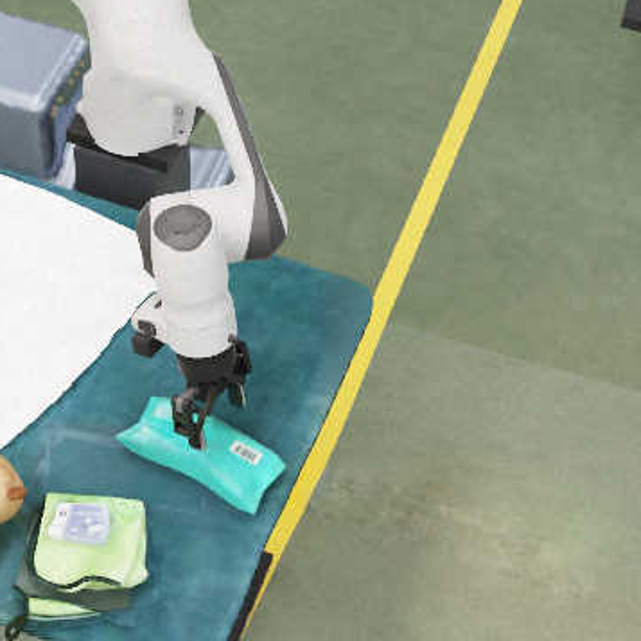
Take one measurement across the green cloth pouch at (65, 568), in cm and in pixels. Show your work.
Actual span ≈ 16.5 cm
Edge pixels: (19, 566), (147, 574)
Span in the image = sqrt((147 - 19)^2 + (574 - 566)^2) = 128 px
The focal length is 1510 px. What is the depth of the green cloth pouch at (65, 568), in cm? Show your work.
Distance from the camera = focal length * actual span / span in the image = 1510 * 16.5 / 128 = 194.6 cm
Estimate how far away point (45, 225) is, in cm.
228.3
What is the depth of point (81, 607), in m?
1.921
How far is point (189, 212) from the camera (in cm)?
178.5
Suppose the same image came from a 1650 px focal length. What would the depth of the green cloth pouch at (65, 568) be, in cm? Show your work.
Distance from the camera = focal length * actual span / span in the image = 1650 * 16.5 / 128 = 212.7 cm
